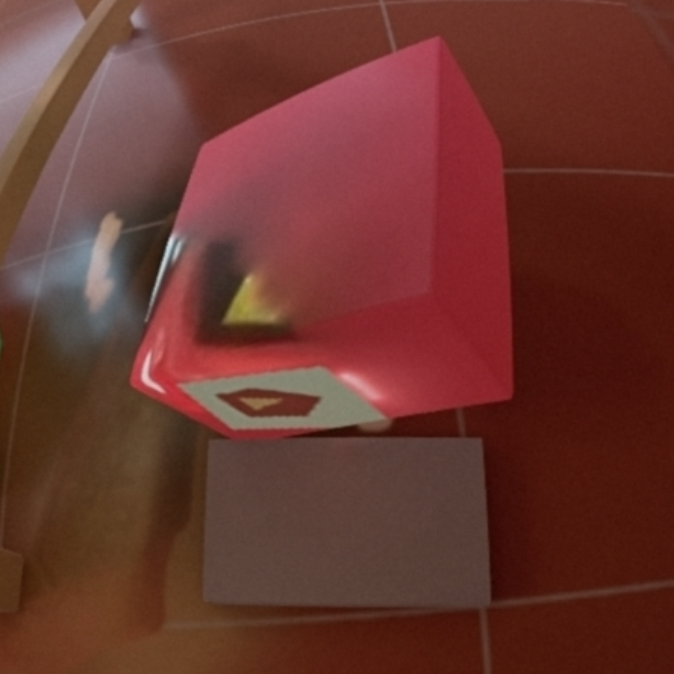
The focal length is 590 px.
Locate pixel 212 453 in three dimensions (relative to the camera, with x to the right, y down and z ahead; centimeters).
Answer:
(-6.9, 6.3, 31.7)

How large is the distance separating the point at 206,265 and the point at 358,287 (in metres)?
0.098

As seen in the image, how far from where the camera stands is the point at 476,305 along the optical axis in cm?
22.8

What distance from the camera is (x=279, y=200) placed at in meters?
0.272

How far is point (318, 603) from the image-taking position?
10.57 inches

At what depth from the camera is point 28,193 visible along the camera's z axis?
370 mm

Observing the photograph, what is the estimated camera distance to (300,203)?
26.1 centimetres

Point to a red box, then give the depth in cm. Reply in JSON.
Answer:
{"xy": [333, 247], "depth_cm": 23.1}

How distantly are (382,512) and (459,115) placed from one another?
20.0 centimetres

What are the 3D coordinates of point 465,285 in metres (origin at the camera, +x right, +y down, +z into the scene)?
(0.048, -0.021, 0.221)

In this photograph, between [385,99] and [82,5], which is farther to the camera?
[82,5]

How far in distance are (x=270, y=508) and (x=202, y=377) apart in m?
0.084

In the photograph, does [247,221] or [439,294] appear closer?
[439,294]

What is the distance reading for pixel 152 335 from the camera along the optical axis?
278 millimetres

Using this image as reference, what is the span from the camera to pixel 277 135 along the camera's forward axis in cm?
30.8

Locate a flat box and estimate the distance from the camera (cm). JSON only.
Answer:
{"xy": [371, 529], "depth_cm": 28.3}

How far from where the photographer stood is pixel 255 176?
0.298 meters

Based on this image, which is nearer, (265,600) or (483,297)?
(483,297)

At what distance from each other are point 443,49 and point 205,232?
0.151 metres
